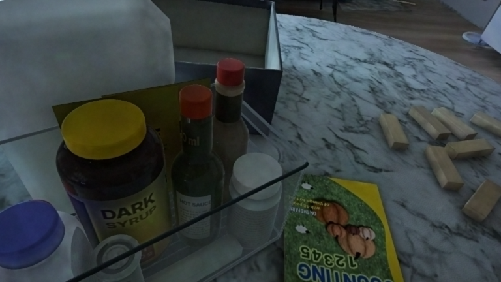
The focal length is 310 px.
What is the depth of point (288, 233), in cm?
34.4
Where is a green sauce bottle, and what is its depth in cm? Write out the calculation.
Location: (190, 168)
Opposite edges: (170, 170), (224, 169)
Size in the image = √((224 − 170)² + (170 − 169)²) = 54 px
Real size ≈ 4.7 cm
Depth = focal length × real size ÷ size in the image = 310 × 4.7 ÷ 54 = 27.0 cm
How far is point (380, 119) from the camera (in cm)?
54.2
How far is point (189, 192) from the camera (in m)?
0.27
